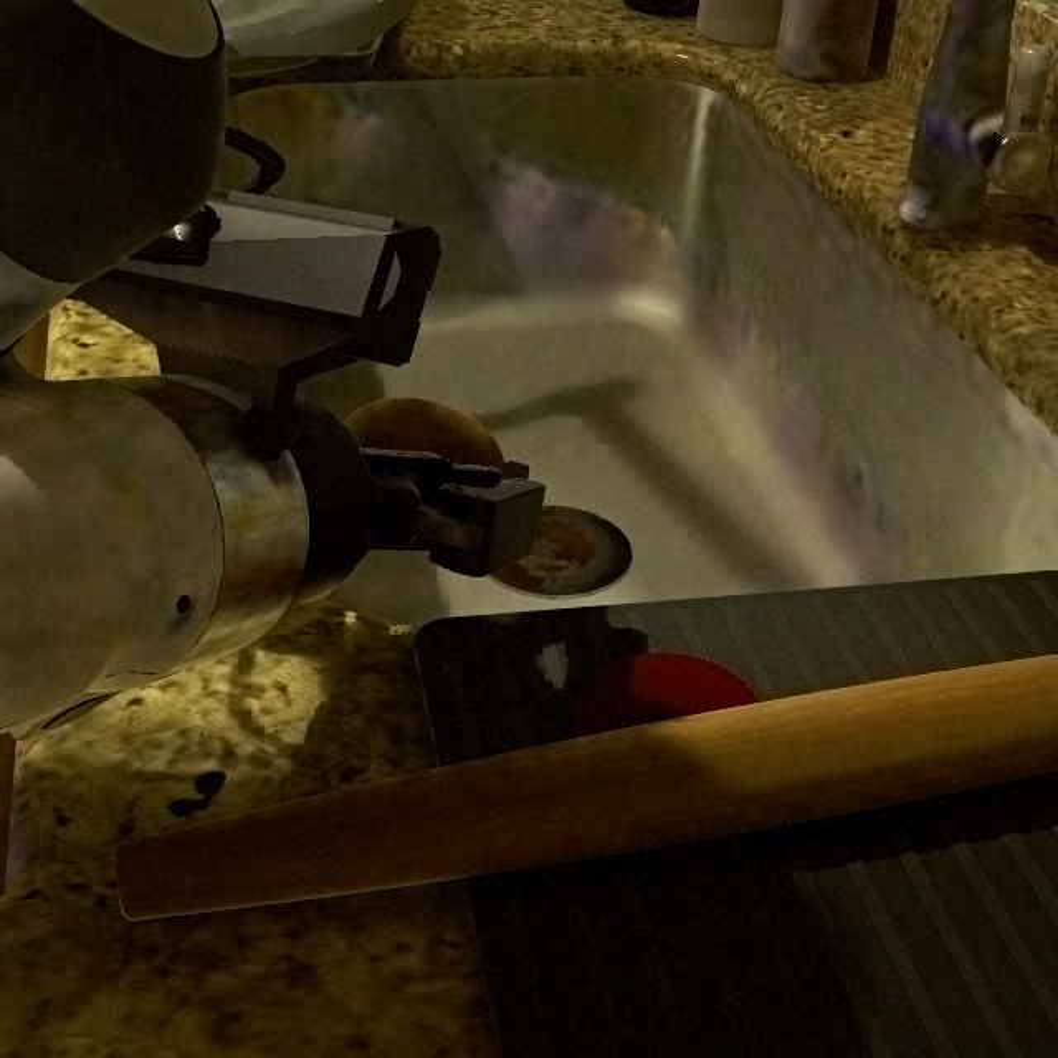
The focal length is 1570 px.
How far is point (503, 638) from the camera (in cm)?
60.1
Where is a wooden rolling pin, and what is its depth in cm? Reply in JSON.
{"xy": [657, 809], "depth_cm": 48.8}
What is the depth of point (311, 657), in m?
0.606
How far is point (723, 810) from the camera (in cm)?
49.4
